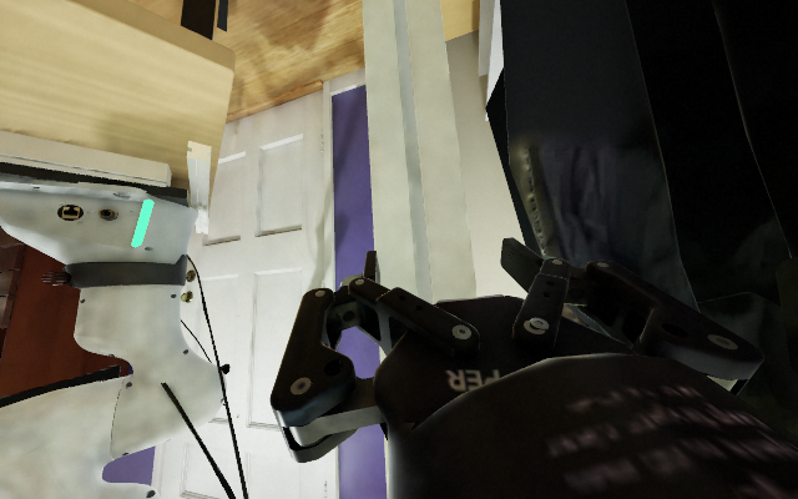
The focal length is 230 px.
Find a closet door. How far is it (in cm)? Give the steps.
Location: (439, 134)
Opposite edges: (418, 152), (458, 148)
Span in pixels = sqrt((458 - 418)^2 + (152 - 148)^2) = 40 px
True span: about 3.5 cm
Distance from the camera = focal length * true span / span in pixels = 230 * 3.5 / 40 = 20.1 cm
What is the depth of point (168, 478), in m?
1.104
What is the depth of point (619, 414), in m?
0.030
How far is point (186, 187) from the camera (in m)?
0.456
